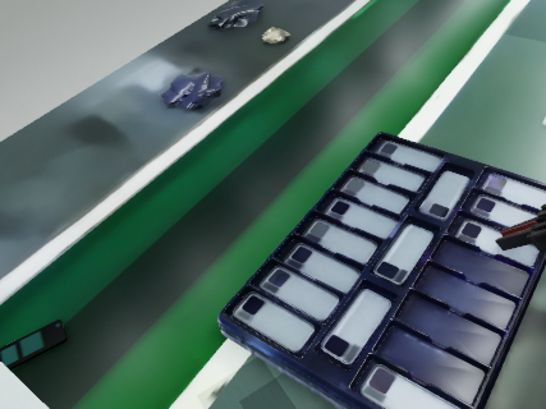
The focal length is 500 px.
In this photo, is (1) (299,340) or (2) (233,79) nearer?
(1) (299,340)

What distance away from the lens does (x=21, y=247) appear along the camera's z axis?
1025 mm

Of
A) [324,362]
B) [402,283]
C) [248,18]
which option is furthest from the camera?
[248,18]

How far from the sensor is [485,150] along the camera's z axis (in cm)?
107.7

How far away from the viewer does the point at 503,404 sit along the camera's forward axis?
69.6cm

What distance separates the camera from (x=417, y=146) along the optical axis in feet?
3.42

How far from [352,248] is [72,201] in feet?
2.07

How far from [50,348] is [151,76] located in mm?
869

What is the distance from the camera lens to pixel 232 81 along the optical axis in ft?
4.58

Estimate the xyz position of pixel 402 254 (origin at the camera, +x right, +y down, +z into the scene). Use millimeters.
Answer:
(224, 87, 857)

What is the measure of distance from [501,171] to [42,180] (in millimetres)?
1000

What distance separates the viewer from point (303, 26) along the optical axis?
1.59m

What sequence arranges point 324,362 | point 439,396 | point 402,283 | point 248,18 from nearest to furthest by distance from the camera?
point 439,396 < point 324,362 < point 402,283 < point 248,18

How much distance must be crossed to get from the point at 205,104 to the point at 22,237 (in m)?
0.55

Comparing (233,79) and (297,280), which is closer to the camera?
(297,280)

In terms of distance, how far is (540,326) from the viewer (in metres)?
0.77

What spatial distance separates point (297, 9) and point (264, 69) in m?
0.39

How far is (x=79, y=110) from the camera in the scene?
1.37 meters

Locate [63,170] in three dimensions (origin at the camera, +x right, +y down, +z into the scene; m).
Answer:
(-0.494, -0.080, 1.189)

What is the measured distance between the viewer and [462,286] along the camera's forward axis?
31.46 inches

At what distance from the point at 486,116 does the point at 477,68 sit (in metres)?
0.22

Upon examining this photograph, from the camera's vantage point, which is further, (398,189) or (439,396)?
(398,189)

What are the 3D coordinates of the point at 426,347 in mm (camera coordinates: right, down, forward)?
(228, 211, 733)
